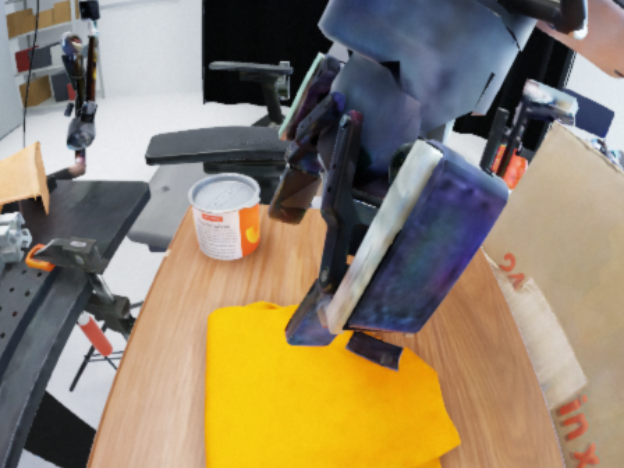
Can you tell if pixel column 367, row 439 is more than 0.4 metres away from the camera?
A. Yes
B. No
B. No

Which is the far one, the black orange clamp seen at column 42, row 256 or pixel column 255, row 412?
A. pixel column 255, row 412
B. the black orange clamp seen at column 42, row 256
B. the black orange clamp seen at column 42, row 256

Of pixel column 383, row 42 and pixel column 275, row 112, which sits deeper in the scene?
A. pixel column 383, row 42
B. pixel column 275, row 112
B. pixel column 275, row 112

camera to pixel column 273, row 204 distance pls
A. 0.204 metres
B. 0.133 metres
A. 0.204 metres

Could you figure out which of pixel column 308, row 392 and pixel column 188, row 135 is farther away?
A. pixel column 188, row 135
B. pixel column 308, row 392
A. pixel column 188, row 135

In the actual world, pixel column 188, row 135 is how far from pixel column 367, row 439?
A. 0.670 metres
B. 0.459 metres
B. 0.459 metres

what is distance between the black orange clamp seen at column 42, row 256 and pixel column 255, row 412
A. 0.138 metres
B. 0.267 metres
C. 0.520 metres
B. 0.267 metres

